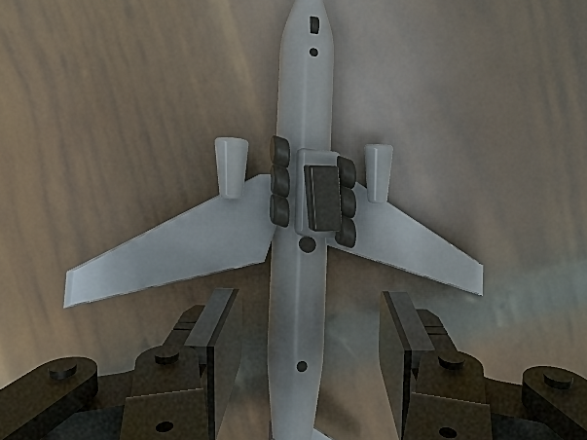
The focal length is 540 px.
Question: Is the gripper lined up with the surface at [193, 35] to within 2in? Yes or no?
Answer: no

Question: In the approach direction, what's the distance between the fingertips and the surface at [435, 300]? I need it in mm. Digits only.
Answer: 31

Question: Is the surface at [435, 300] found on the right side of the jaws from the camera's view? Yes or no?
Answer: yes

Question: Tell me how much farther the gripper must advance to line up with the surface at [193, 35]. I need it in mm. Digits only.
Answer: 32

